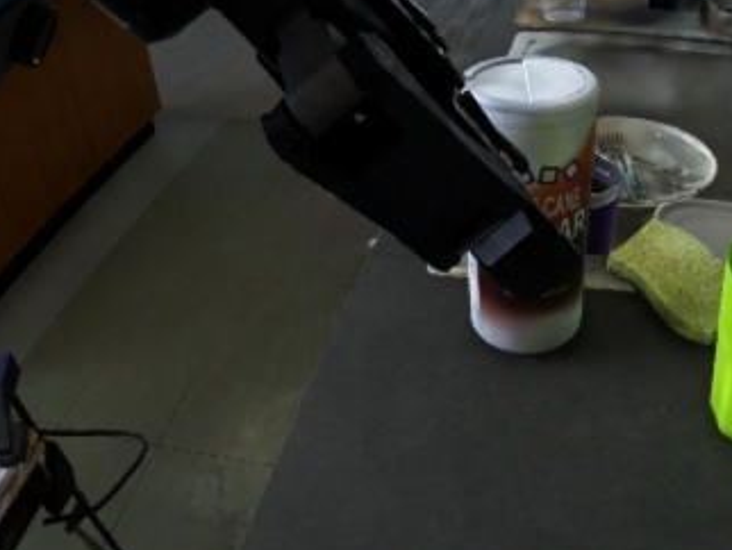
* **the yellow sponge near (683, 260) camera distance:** 50.2 centimetres.
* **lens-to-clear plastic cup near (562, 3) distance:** 95.9 centimetres.
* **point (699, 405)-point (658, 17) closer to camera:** Point (699, 405).
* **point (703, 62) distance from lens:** 86.9 centimetres.
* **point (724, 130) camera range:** 91.1 centimetres.
